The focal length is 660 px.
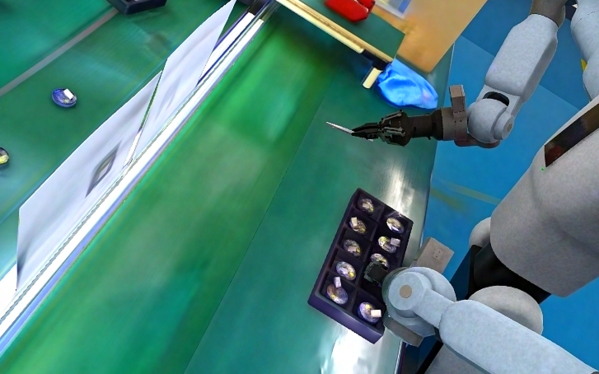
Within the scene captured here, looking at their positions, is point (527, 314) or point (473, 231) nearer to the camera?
point (527, 314)

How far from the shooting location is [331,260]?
121.6cm

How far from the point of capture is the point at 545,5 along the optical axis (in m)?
1.404

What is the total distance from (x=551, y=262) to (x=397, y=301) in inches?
15.58

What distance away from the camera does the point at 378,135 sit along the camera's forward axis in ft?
4.784

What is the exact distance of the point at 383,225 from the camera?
54.74 inches

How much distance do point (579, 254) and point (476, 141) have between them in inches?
16.39

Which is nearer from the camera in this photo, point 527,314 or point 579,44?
point 527,314

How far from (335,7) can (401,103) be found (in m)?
0.311

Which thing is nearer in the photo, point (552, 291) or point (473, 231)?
point (552, 291)

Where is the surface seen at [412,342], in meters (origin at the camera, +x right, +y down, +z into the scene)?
(0.154, 0.212, 0.894)

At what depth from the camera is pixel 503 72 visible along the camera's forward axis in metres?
1.409

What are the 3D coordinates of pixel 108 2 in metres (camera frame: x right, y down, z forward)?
(-0.436, -0.422, 1.496)

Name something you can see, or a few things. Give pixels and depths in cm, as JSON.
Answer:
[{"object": "black tray", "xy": [136, 7], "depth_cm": 150.1}, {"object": "blue crumpled cloth", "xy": [414, 95], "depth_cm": 179.7}]

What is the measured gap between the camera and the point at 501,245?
1177mm

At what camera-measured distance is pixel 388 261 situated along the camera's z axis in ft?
4.308

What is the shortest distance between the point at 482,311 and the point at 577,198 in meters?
0.337

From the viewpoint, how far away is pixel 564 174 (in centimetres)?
105.7
